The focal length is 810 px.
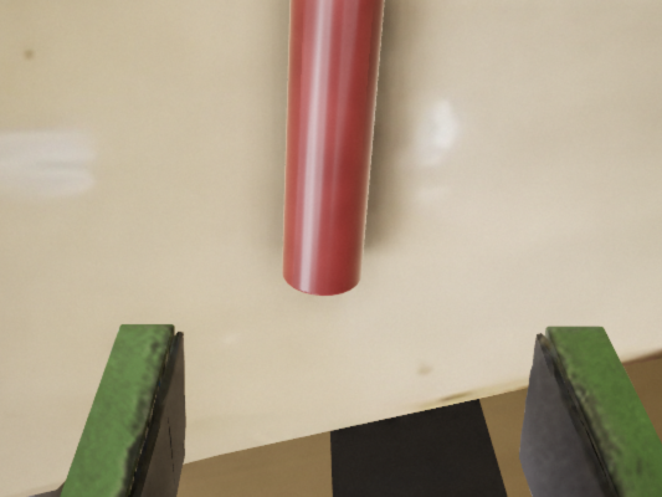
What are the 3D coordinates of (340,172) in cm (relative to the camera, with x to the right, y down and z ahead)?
(0.2, -1.5, 15.8)

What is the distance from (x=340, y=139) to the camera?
154mm

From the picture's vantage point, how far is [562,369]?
3.82 inches

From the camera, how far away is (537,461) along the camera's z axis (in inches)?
4.13

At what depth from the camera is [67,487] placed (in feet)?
0.257

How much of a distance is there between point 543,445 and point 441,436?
0.602 meters

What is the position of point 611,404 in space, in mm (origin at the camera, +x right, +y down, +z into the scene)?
(31, 17, 91)

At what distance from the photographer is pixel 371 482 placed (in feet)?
2.162

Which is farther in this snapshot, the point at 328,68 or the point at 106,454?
the point at 328,68

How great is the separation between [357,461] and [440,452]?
71 millimetres

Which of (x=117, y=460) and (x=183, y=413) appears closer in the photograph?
(x=117, y=460)

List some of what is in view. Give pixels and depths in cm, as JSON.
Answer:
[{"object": "red tube", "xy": [326, 214], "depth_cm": 16.2}]

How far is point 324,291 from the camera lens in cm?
17.0

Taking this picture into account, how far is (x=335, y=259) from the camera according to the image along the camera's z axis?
167 mm

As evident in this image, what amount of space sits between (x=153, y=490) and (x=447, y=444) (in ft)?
2.019

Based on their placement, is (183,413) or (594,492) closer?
(594,492)

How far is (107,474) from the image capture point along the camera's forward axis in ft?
0.262
